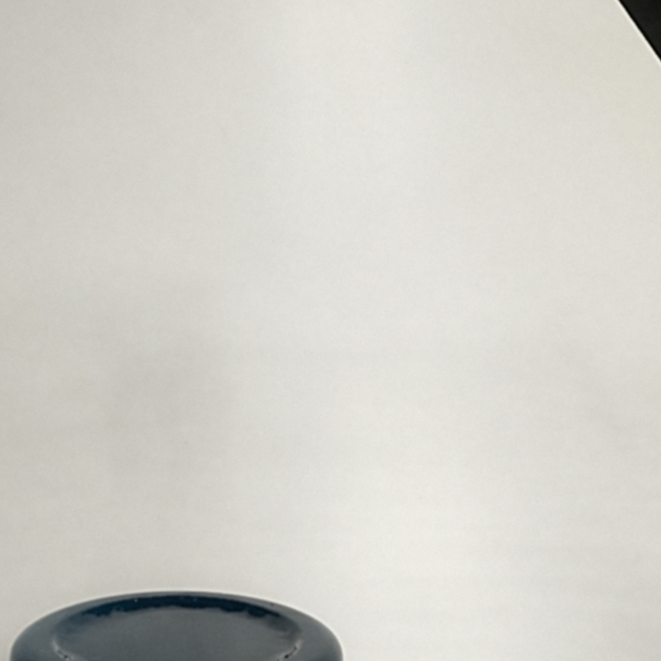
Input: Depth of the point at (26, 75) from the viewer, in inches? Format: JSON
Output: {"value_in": 24.9}
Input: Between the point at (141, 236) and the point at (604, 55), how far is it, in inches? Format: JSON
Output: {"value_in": 18.6}
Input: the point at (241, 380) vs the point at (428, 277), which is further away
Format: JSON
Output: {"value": "point at (428, 277)"}
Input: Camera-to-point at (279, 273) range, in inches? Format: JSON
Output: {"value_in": 19.6}
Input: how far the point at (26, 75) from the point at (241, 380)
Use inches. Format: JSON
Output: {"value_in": 15.0}
